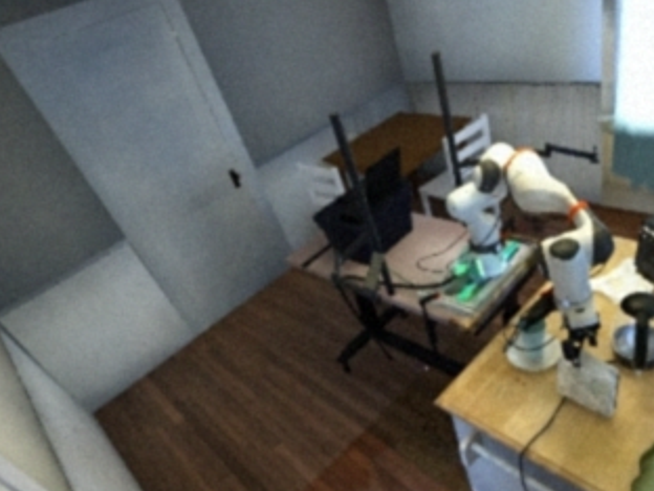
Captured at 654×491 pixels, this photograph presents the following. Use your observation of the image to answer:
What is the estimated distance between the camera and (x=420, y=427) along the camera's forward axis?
244.2cm

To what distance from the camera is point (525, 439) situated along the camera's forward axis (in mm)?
1239

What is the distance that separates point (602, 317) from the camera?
149.8 centimetres

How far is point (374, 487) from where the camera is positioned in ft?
7.367

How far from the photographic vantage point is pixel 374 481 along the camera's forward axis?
227.4 centimetres

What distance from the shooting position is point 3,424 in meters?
1.676
